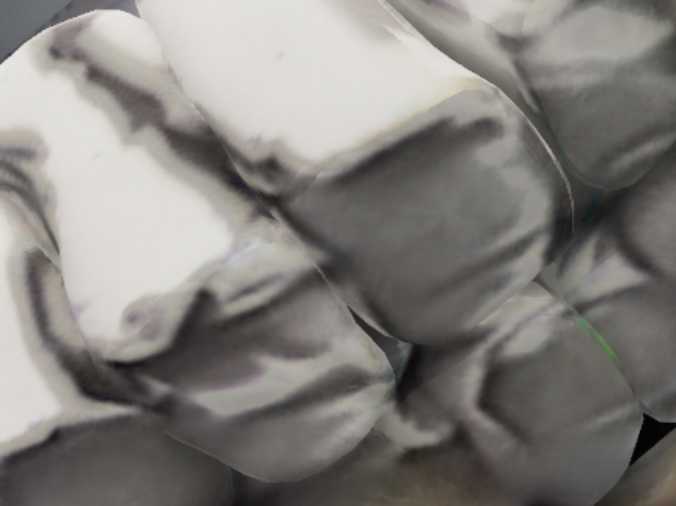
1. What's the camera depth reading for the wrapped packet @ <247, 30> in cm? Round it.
About 65 cm.
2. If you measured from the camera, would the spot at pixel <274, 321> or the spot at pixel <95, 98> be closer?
The spot at pixel <274, 321>.
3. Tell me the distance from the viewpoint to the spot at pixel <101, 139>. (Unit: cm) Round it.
About 66 cm.
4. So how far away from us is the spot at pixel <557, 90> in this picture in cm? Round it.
About 60 cm.
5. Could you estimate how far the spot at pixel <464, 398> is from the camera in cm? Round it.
About 61 cm.
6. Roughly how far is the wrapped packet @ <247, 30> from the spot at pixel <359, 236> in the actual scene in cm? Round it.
About 9 cm.
